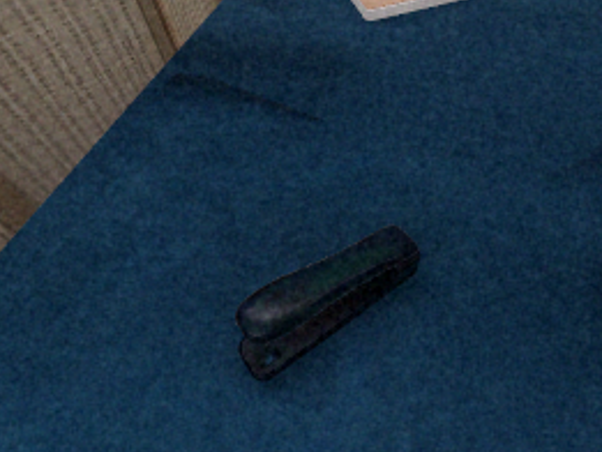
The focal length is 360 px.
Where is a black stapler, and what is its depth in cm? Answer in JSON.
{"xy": [328, 282], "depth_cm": 18.7}
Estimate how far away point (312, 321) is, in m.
0.216
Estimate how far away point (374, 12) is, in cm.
40.8
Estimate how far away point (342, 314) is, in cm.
21.7
